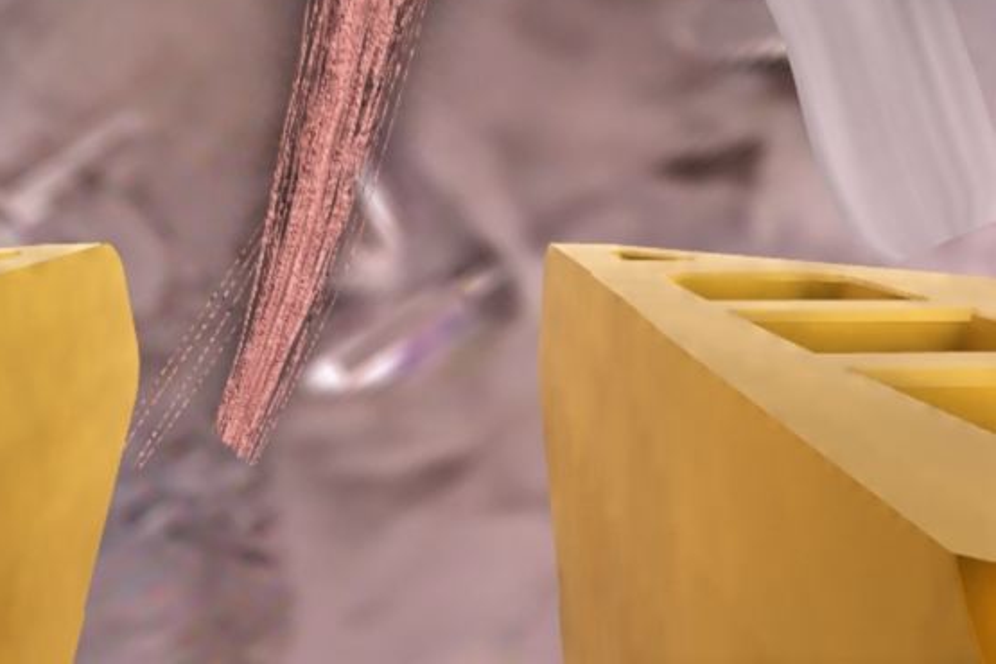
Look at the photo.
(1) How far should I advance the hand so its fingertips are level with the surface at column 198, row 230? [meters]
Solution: 0.077
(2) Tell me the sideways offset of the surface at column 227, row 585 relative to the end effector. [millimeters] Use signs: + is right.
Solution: -33
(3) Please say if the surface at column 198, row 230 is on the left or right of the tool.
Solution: left
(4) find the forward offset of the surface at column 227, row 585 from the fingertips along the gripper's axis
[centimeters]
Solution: 5.6
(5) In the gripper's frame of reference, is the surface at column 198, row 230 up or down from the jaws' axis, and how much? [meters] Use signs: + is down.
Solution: 0.034
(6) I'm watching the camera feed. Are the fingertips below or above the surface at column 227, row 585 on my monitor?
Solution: above
